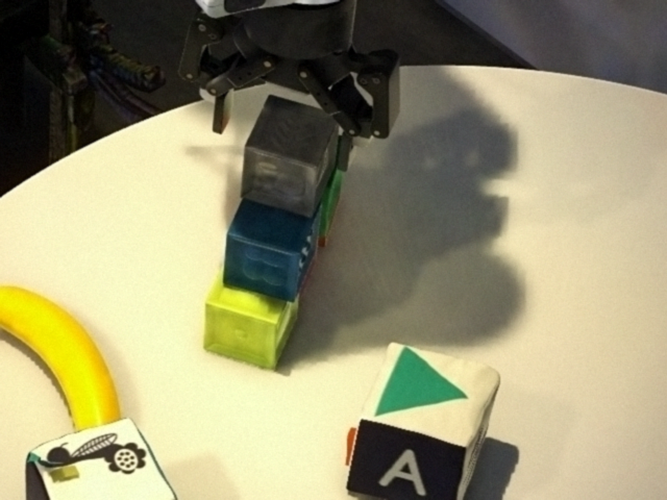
(1) Compute the norm of the vector from the lime green block at <241, 327> to the yellow banana at <47, 328>. Measure in meters. Format: JSON
Solution: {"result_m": 0.14}
(2) What distance is the lime green block at <241, 327> from the camera at? Measure in meters. Format: JSON
Solution: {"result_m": 1.90}
(3) Find the distance between the yellow banana at <47, 328> and the camera. Measure in meters. Format: JSON
Solution: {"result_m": 1.88}
(4) Could you tell me how far apart the blue block at <266, 254> and the soft block at <410, 407> really are? Measure in meters. Format: JSON
Solution: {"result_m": 0.16}
(5) In this picture, how far from the camera is the blue block at <266, 254>? Measure in meters. Format: JSON
Solution: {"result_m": 1.87}
(6) Camera-to-grey block at <288, 145> range? Measure in meters. Format: JSON
Solution: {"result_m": 1.85}
